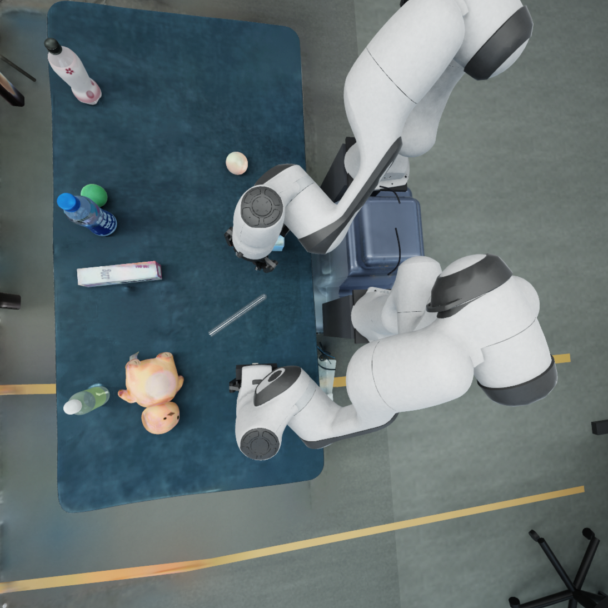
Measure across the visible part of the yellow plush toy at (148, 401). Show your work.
True size ≈ 17.9 cm
Opposite edges: (145, 429), (154, 358)
Apparent size = √((154 − 145)² + (429 − 358)²) = 72 px
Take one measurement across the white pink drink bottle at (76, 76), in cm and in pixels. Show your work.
True size ≈ 16.1 cm
Opposite edges: (58, 54), (97, 101)
Apparent size = √((97 − 58)² + (101 − 54)²) = 61 px
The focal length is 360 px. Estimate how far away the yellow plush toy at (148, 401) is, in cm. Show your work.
Depth = focal length × true size / apparent size = 360 × 17.9 / 72 = 89.5 cm
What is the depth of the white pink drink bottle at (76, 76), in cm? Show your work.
Depth = focal length × true size / apparent size = 360 × 16.1 / 61 = 95.0 cm
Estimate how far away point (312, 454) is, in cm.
110.1
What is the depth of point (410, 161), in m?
2.067
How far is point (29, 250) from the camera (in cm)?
164.0
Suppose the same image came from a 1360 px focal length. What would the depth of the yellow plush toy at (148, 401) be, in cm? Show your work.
Depth = focal length × true size / apparent size = 1360 × 17.9 / 72 = 338.1 cm
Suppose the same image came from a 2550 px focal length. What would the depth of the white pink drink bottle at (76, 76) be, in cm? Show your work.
Depth = focal length × true size / apparent size = 2550 × 16.1 / 61 = 673.0 cm
